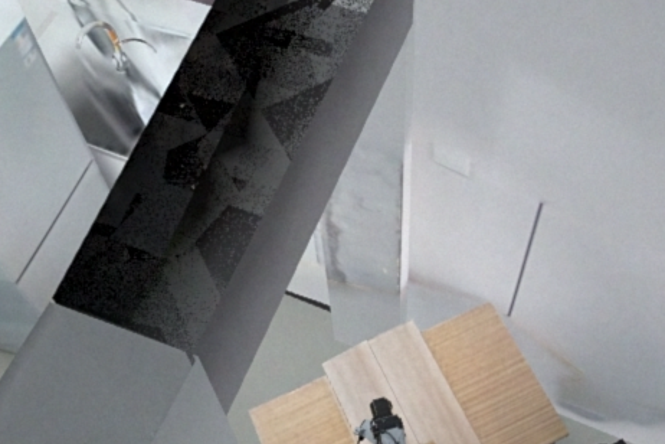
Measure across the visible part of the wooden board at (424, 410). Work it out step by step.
True span ≈ 17.1 cm
Edges: (407, 420), (456, 395)
Span in pixels = sqrt((456 - 407)^2 + (420 - 395)^2) = 55 px
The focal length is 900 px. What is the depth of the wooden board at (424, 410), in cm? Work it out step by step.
Depth = focal length * true span / span in pixels = 900 * 17.1 / 55 = 279.8 cm
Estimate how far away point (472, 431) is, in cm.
274.9
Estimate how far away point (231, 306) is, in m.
1.317
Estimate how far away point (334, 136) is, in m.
1.584
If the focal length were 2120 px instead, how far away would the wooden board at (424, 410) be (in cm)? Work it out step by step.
Depth = focal length * true span / span in pixels = 2120 * 17.1 / 55 = 659.1 cm
